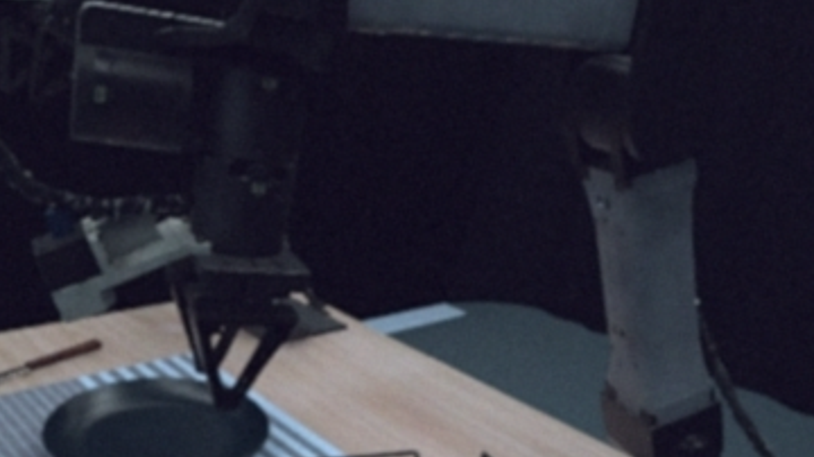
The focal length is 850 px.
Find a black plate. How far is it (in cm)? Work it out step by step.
Location: (109, 419)
Endpoints: (41, 433), (268, 433)
Size in the image = 268 - 41 = 227 px
Real size ~ 20.8 cm
Depth = focal length * real size / size in the image = 850 * 20.8 / 227 = 77.9 cm
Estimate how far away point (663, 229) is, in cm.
56.6
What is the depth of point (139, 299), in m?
2.41
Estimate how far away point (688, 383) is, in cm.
61.6
